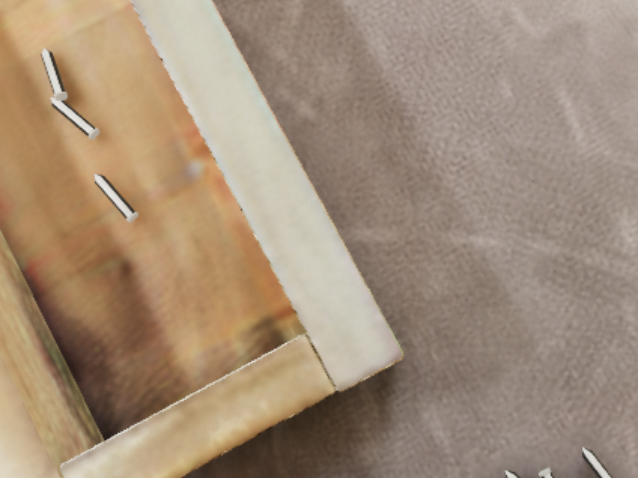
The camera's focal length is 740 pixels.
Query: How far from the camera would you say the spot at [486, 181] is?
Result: ~18.2 centimetres
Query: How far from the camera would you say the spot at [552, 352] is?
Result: ~17.5 centimetres
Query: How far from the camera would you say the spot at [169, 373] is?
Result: ~17.1 centimetres
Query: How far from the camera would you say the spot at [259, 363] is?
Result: ~14.2 centimetres
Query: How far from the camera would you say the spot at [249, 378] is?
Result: ~14.2 centimetres
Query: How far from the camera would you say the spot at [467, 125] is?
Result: ~18.4 centimetres
